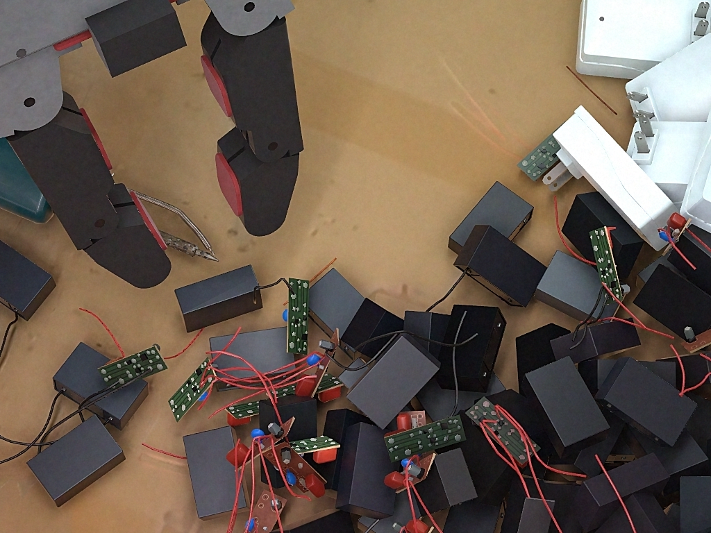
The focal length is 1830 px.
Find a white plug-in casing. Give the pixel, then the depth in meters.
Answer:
(638, 202), 1.049 meters

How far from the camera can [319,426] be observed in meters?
1.06

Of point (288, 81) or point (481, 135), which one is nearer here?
point (288, 81)

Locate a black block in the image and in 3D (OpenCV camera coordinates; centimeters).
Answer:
(71, 473), at (-16.0, 11.7, 103.4)

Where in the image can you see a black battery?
(209, 309)

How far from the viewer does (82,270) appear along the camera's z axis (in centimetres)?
109.8

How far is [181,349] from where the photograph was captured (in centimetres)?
108.0

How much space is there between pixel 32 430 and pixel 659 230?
1.257 ft

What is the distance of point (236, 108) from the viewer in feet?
3.17

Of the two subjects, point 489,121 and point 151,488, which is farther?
point 489,121

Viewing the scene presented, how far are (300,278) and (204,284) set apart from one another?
64mm

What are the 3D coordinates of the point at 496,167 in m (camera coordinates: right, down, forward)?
(0.087, -0.061, 1.125)

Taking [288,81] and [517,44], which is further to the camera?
[517,44]

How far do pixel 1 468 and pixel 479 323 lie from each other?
11.32 inches

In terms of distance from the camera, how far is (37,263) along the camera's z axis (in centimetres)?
109.9

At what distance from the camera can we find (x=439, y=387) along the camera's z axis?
1.05 m

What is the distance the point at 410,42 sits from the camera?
1.16 m

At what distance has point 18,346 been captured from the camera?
1.08 meters

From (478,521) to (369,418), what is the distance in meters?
0.08

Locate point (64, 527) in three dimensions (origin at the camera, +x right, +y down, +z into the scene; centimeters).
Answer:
(-16.5, 14.9, 104.0)
